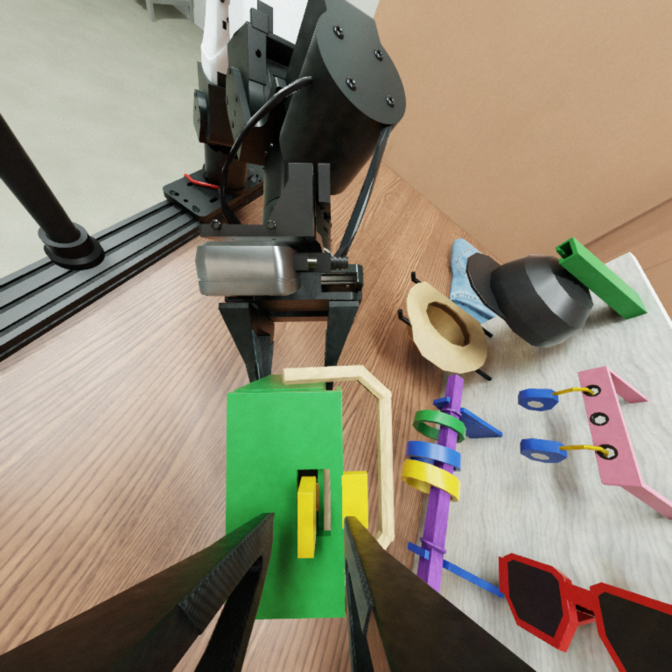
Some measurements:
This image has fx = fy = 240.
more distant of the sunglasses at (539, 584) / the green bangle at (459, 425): The green bangle
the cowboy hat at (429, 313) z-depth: 16.4 in
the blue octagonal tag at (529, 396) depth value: 9.1 in
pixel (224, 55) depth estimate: 9.8 in
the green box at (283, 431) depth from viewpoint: 4.6 in
